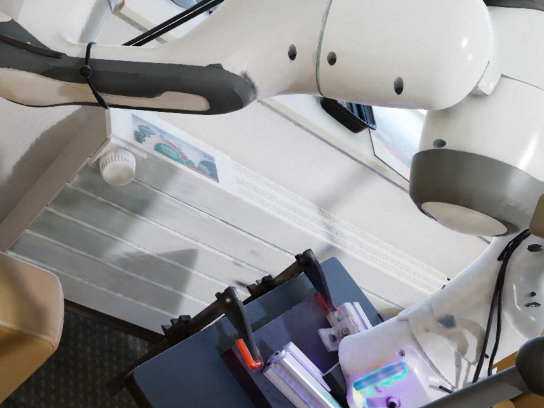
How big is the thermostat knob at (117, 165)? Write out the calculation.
Real size ≈ 6.8 cm
Opposite edges: (117, 148), (117, 186)
Size in pixels = 186 - 148 = 38 px
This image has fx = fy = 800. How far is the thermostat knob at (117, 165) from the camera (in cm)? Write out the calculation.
Depth = focal length · real size / size in pixels = 800 · 6.8 / 38 = 143.2 cm
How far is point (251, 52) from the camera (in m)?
0.604
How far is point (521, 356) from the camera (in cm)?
56.6
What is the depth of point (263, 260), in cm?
170.9
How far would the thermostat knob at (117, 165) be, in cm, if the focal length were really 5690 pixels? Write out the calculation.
Depth = focal length · real size / size in pixels = 5690 · 6.8 / 38 = 1018.2 cm
